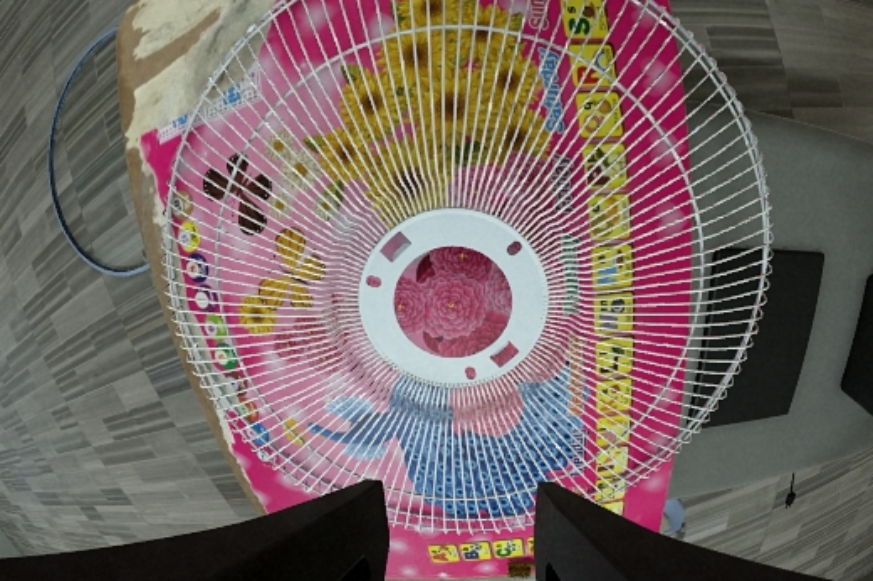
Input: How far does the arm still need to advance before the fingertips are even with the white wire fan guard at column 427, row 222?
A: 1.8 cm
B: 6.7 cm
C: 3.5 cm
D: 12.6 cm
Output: D
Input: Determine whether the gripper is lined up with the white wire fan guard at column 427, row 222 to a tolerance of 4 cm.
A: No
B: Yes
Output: A
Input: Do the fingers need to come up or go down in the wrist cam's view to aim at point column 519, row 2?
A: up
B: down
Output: A
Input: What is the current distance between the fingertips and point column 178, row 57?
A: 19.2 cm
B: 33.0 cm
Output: B
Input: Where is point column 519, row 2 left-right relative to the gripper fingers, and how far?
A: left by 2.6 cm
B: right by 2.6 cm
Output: B
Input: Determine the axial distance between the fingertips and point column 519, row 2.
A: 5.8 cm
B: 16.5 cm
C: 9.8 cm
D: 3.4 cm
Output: B
